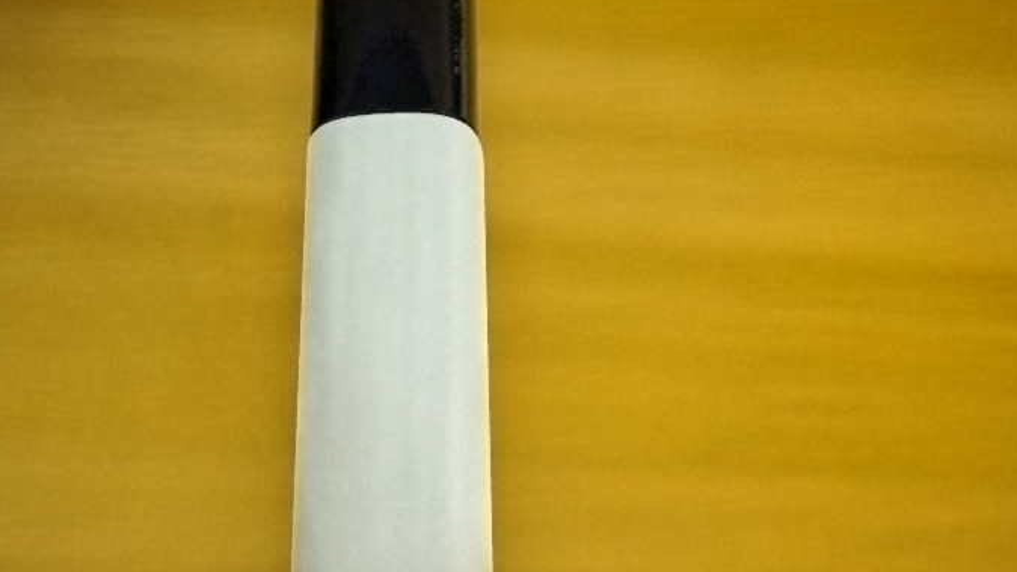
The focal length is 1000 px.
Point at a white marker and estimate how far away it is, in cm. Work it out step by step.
Location: (382, 278)
Opposite edges: (296, 445), (490, 445)
Apparent size = 490 - 296 = 194 px
Physical size: about 1.7 cm
Distance from the camera = focal length * physical size / apparent size = 1000 * 1.7 / 194 = 8.8 cm
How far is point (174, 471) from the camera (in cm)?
13.1
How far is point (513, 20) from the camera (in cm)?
16.1
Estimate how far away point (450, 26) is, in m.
0.10
